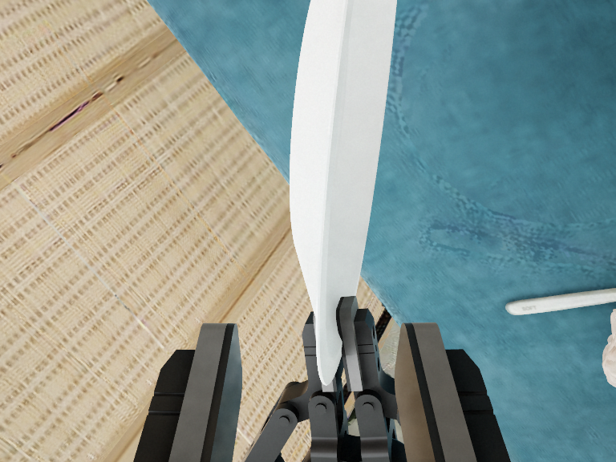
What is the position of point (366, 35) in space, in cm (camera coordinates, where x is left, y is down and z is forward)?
(-2.9, -9.6, 27.2)

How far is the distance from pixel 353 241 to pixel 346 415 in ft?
0.289

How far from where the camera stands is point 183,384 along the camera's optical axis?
0.343 ft

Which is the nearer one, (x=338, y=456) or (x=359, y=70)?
(x=338, y=456)

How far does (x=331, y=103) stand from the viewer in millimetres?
120

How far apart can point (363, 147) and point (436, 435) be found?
0.223 meters

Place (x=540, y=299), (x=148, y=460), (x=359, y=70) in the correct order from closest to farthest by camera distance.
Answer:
(x=148, y=460), (x=359, y=70), (x=540, y=299)

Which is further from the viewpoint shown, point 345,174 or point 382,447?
point 345,174

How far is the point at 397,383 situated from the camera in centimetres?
12.1

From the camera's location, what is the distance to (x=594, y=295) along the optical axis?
1.546 feet

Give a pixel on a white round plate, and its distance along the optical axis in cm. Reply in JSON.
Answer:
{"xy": [329, 173], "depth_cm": 12.5}

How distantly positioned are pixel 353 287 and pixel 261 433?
82 mm

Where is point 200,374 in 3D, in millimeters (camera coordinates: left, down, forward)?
(20, 26, 101)

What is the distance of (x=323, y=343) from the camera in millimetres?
163

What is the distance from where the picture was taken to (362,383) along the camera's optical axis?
0.244m

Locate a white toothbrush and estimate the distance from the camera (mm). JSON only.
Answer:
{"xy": [528, 304], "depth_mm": 516}

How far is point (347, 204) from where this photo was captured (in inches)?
11.41

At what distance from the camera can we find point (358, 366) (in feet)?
0.783

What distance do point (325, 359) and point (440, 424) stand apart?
0.275ft
